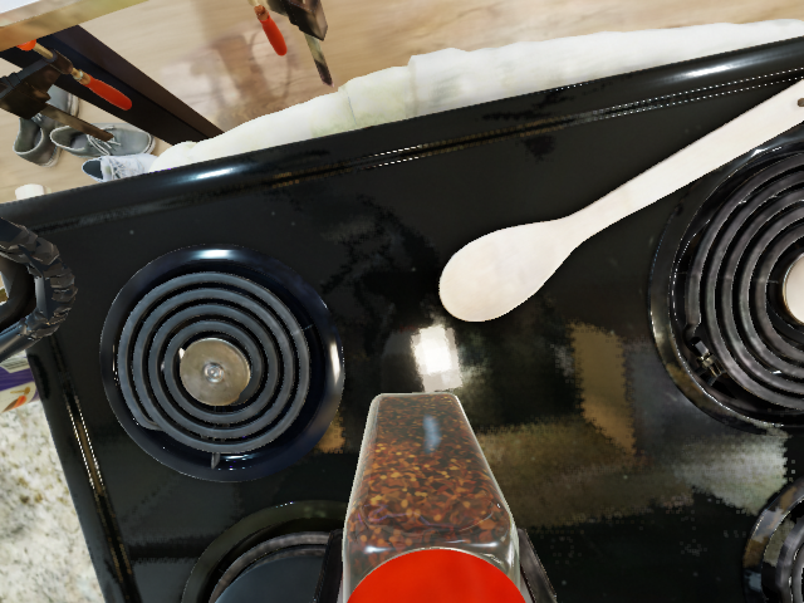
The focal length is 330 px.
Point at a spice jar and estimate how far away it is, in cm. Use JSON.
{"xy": [417, 437], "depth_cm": 15.3}
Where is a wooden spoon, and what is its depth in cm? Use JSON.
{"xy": [509, 256], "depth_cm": 24.0}
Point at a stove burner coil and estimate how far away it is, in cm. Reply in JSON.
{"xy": [789, 294], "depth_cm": 23.7}
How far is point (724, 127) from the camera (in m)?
0.227
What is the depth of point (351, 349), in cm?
25.5
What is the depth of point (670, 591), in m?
0.274
